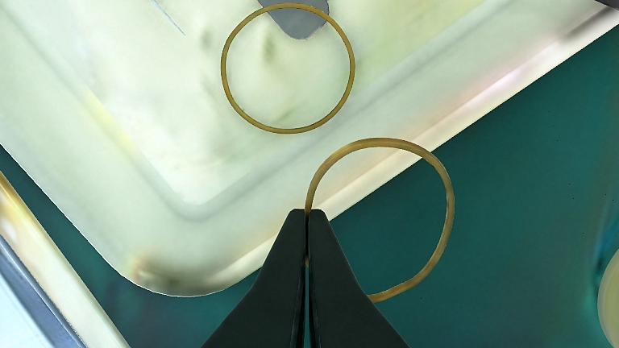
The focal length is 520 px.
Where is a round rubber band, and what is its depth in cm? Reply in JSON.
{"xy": [259, 11], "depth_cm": 16.7}
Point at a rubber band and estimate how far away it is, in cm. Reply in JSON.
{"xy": [315, 181], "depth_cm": 10.7}
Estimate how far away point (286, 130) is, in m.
0.181
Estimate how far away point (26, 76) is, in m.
0.168
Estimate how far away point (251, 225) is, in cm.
17.8
